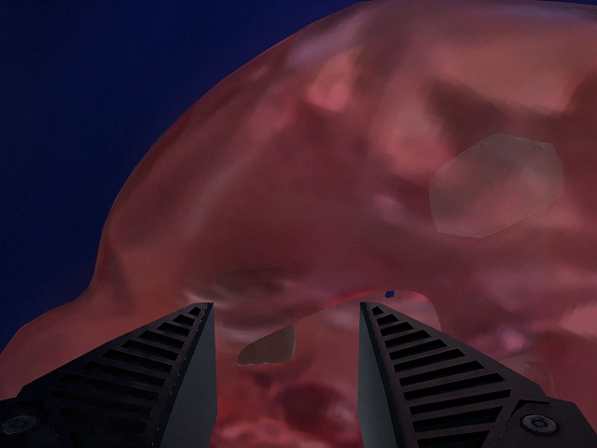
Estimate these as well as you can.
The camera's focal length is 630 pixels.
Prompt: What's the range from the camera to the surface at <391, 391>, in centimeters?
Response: roughly 10.1 centimeters

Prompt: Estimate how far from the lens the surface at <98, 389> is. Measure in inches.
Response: roughly 4.0 inches

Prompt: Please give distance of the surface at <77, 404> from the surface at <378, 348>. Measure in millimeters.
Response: roughly 52 millimeters

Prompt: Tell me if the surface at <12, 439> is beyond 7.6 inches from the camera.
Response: nope

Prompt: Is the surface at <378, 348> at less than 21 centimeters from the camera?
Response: yep

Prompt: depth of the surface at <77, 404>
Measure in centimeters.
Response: roughly 9.7 centimeters

